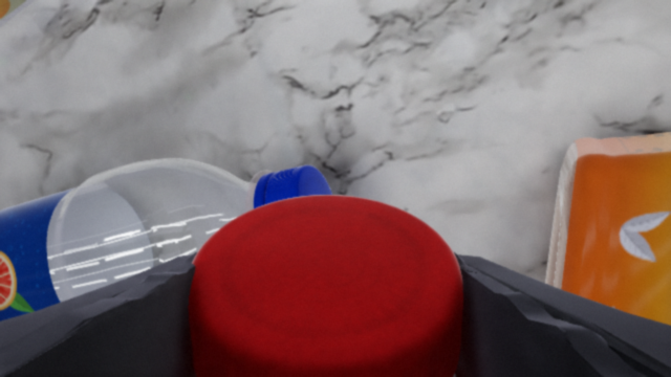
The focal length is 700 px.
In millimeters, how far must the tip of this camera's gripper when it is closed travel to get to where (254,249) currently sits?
13

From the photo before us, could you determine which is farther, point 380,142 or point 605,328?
point 380,142

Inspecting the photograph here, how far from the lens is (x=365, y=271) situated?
7.8cm

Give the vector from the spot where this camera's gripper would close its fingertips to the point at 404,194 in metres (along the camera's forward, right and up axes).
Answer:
(0.160, 0.026, 0.005)

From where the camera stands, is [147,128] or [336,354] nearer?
[336,354]

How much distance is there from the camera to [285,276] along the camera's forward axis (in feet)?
0.254

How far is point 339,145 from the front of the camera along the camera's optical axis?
258 millimetres

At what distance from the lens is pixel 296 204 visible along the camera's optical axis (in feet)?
0.296

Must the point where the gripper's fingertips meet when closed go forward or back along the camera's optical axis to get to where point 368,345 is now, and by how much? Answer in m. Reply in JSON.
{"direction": "back", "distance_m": 0.023}

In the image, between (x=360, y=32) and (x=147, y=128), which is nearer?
(x=360, y=32)

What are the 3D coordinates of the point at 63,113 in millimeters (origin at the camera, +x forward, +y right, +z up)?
(300, -117, 32)

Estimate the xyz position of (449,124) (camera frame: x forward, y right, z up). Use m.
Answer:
(0.242, 0.039, 0.022)

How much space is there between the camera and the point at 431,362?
0.237 ft

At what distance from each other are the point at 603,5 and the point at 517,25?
2.7cm

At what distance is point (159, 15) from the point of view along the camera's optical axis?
275 mm

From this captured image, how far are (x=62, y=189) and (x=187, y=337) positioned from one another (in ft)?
0.834

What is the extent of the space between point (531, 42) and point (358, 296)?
0.576 feet

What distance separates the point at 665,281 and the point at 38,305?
7.80 inches

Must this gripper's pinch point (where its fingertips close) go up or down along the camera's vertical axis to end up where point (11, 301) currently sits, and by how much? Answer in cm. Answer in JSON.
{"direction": "down", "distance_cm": 3.3}

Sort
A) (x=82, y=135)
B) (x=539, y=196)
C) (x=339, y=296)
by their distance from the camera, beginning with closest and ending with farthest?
(x=339, y=296), (x=539, y=196), (x=82, y=135)

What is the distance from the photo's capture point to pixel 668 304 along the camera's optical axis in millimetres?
161

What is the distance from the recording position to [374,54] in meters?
0.247

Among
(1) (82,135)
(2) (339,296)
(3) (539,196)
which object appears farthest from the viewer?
(1) (82,135)

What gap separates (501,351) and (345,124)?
0.197 meters

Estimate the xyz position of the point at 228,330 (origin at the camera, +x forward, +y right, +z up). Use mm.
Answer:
(71, -11, -14)

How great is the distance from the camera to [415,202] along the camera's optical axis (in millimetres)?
251
